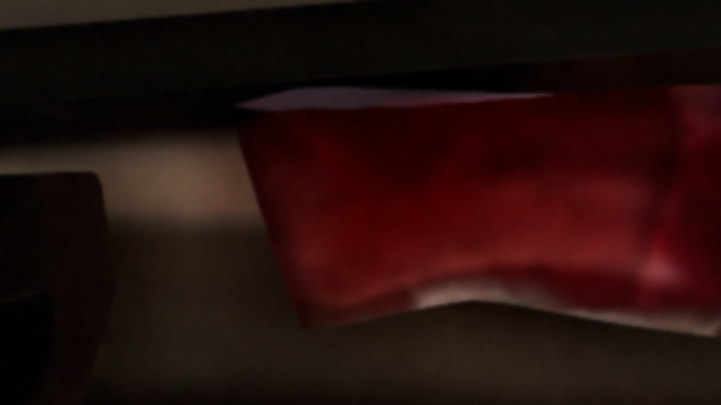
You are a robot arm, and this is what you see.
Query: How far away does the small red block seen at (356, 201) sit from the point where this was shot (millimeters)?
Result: It's roughly 74 mm from the lens.
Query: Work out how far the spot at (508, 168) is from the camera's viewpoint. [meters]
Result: It's roughly 0.077 m from the lens.
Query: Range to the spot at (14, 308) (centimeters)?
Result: Close to 7.8 cm.
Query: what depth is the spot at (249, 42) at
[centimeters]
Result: Roughly 5.2 cm.
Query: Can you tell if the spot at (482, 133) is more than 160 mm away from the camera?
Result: no
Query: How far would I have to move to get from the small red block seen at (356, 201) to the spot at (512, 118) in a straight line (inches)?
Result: 0.6 in
